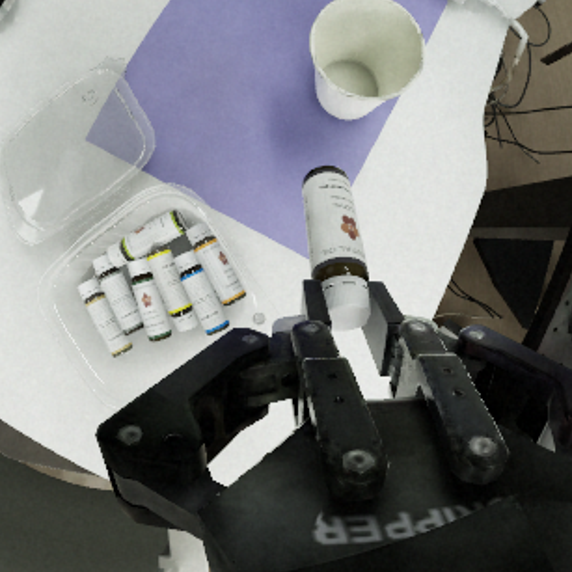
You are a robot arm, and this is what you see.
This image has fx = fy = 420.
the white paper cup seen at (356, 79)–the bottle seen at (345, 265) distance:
280 mm
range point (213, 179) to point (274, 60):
133 mm
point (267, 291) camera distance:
399 mm
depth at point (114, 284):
371 mm
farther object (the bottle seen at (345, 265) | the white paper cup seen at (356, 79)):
the white paper cup
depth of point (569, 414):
84 mm
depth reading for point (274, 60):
369 mm
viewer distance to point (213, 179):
383 mm
